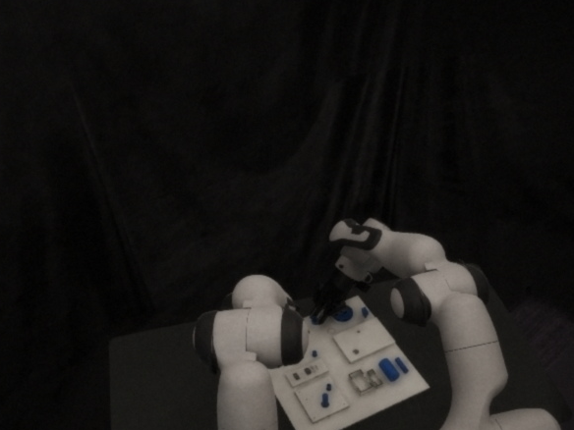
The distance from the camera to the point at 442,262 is 150 cm.
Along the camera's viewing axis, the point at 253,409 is 116 cm out.
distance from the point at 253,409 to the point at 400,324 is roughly 94 cm
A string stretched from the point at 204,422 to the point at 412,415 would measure 56 cm.
